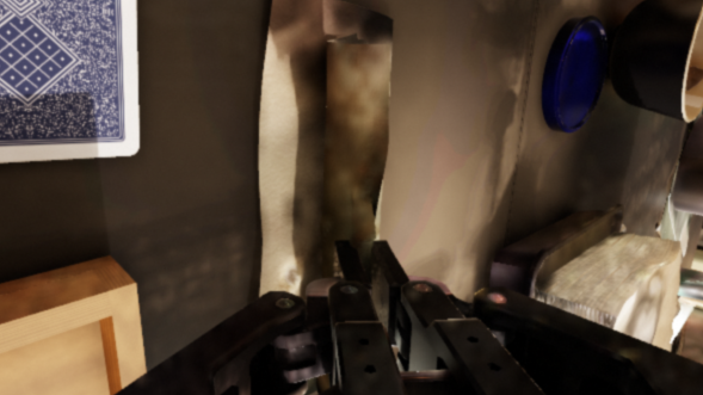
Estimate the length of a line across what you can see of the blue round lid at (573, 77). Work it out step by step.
Real span ≈ 8.5 cm
Endpoints: (562, 132), (586, 15)
Span in pixels = √((586 − 562)² + (132 − 15)²) = 119 px
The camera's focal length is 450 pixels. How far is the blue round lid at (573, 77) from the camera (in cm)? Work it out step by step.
Depth = focal length × real span / span in pixels = 450 × 8.5 / 119 = 32.1 cm
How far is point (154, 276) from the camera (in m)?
0.165
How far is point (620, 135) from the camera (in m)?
0.467
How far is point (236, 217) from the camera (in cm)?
18.2
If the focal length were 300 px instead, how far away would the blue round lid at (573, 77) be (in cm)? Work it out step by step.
Depth = focal length × real span / span in pixels = 300 × 8.5 / 119 = 21.4 cm
